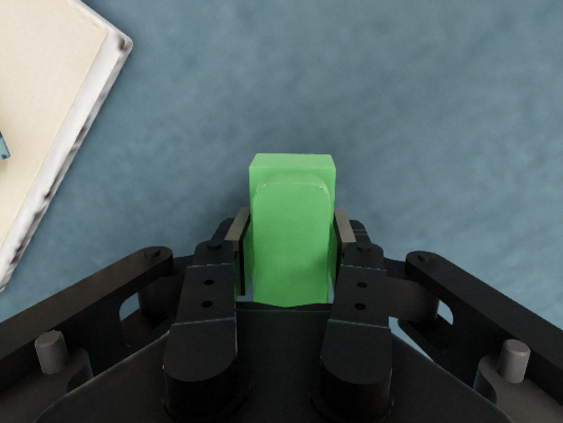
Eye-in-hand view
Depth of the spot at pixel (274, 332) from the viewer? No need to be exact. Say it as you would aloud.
eight centimetres

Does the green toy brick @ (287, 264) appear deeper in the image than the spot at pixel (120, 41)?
no

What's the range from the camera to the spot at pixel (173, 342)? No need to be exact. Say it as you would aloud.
six centimetres

